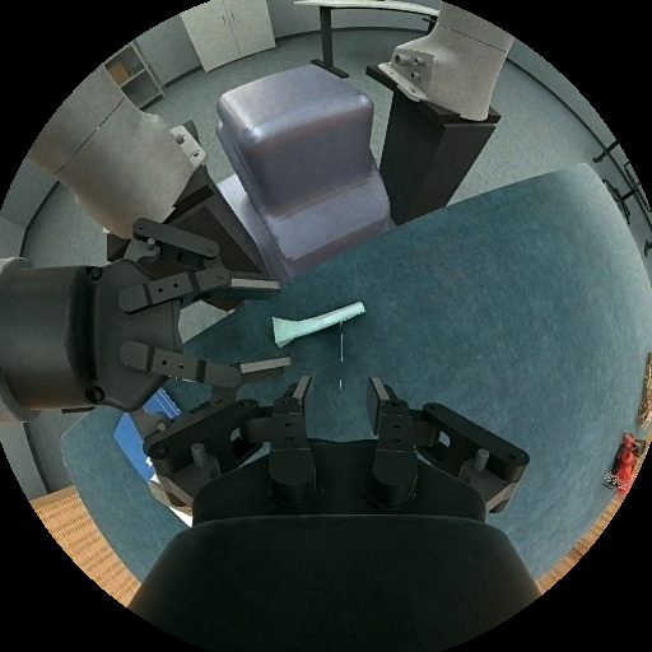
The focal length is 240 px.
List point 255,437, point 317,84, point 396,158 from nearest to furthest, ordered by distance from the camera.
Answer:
point 255,437, point 317,84, point 396,158

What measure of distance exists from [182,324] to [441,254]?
1084 mm

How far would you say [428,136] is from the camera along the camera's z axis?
11.18 inches

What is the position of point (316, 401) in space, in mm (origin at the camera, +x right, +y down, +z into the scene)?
(-8, 65, 196)

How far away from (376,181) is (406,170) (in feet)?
0.27

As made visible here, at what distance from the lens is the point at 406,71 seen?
215mm

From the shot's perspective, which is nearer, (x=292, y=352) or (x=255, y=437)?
(x=255, y=437)

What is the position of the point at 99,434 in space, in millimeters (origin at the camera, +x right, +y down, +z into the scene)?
(-315, 152, 199)

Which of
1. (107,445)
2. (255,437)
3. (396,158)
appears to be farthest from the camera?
(396,158)

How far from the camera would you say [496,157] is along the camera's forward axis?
1.03 metres

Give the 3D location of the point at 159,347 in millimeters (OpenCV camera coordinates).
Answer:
(-86, 11, 102)

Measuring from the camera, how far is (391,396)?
5.00 inches

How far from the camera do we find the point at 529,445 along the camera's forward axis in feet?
0.57

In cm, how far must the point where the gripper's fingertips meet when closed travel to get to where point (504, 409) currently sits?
18.2

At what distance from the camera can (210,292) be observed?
141 millimetres

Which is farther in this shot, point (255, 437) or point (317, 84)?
point (317, 84)

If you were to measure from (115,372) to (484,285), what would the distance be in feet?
0.97

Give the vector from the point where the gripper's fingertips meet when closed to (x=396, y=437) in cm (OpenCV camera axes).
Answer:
(1.4, -0.7, -7.7)

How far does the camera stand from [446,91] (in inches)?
7.56

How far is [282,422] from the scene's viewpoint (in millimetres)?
81

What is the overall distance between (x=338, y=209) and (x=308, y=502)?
0.45 metres

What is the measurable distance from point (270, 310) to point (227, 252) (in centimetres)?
20.3

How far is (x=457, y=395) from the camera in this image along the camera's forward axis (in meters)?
0.19

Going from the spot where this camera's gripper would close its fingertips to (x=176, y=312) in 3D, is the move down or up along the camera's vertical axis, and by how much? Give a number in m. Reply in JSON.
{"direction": "up", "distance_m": 0.051}

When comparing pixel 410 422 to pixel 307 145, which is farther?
pixel 307 145

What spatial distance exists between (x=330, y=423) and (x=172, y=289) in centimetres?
15.9

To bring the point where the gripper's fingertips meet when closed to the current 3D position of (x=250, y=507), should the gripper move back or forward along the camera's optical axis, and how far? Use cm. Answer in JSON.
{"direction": "back", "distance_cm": 10.2}
